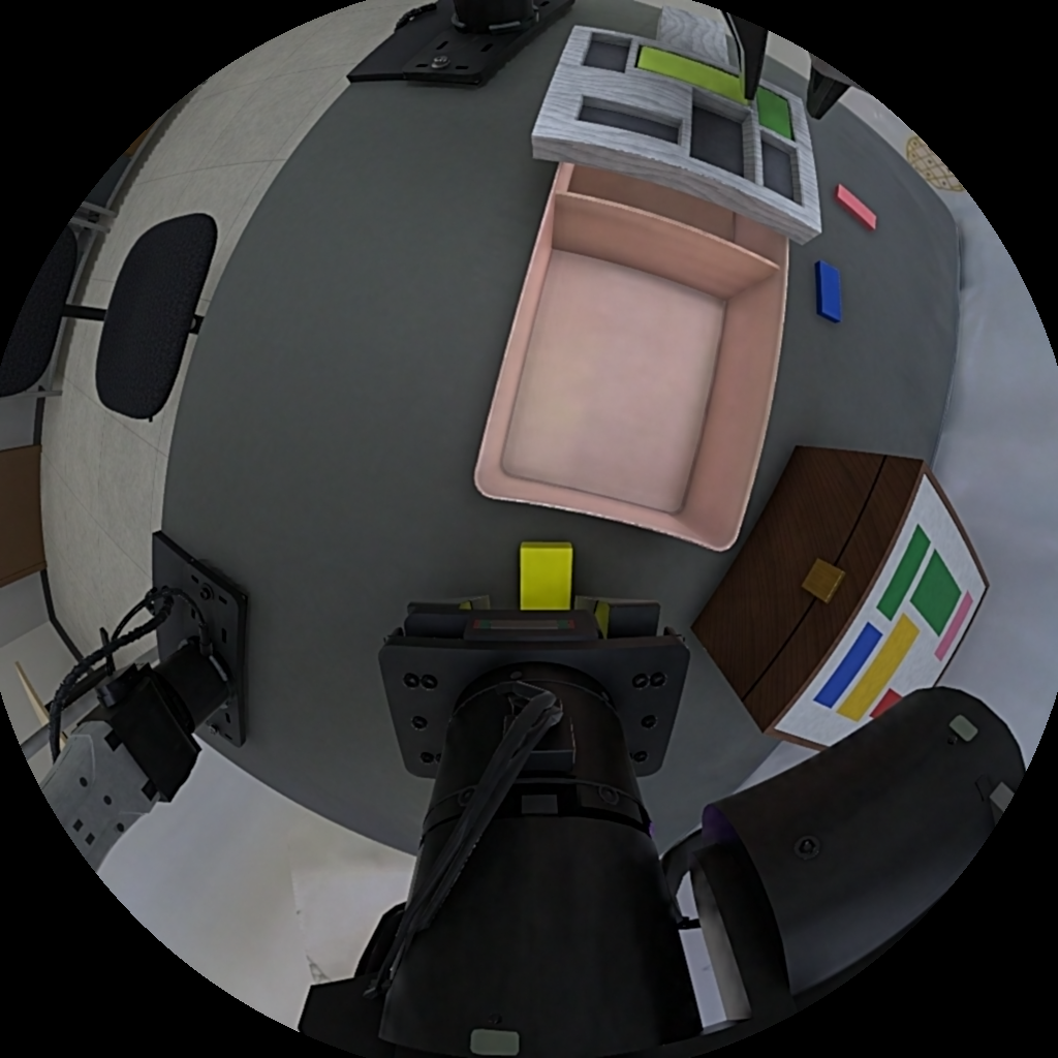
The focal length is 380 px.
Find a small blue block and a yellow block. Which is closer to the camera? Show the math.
Small blue block: pixel (830, 294), depth ≈ 16.7 cm
Yellow block: pixel (536, 570), depth ≈ 21.2 cm
Comparison: 16.7 < 21.2
Closer: small blue block
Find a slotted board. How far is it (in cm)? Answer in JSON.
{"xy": [640, 138], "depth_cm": 9.3}
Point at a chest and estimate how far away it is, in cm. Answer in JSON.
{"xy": [807, 596], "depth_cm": 14.5}
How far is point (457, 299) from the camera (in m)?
0.190
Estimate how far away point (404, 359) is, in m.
0.200
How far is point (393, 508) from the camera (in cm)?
22.1
